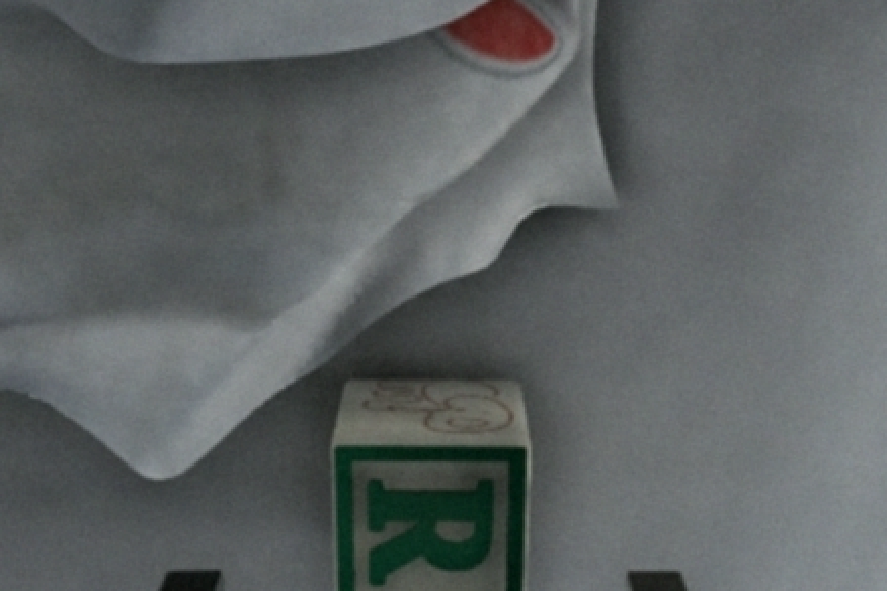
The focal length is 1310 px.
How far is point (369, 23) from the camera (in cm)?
14.7
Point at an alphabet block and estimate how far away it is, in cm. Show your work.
Position in the image: (422, 553)
Edges: (332, 498), (528, 498)
Span in pixels = 528 − 332 = 196 px
True span ≈ 3.0 cm
Distance from the camera = focal length × true span / span in pixels = 1310 × 3.0 / 196 = 20.1 cm
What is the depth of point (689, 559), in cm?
23.8
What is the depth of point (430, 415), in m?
0.208
